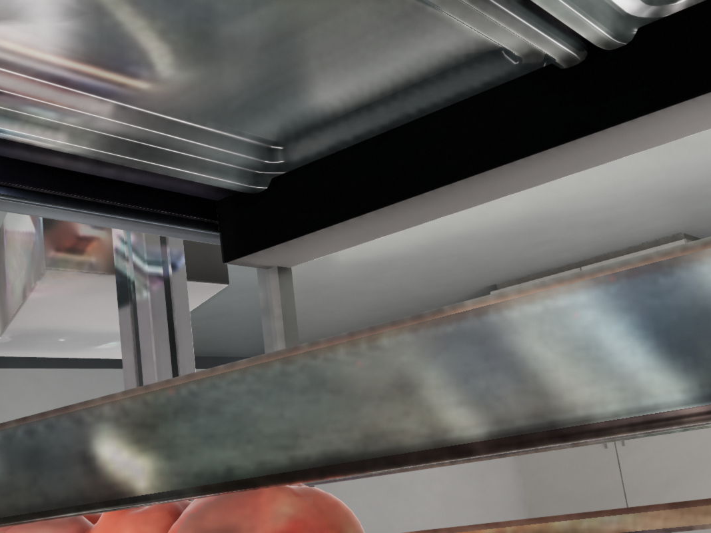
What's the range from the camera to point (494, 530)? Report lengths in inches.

5.6 in, roughly.

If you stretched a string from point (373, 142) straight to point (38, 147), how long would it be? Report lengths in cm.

Roughly 15.2 cm in a straight line.

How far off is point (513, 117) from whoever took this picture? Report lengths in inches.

I'd estimate 15.7 in.

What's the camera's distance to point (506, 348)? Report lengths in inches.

It's roughly 3.1 in from the lens.

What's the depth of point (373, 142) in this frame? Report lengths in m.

Maybe 0.445 m.

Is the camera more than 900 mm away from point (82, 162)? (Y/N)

N

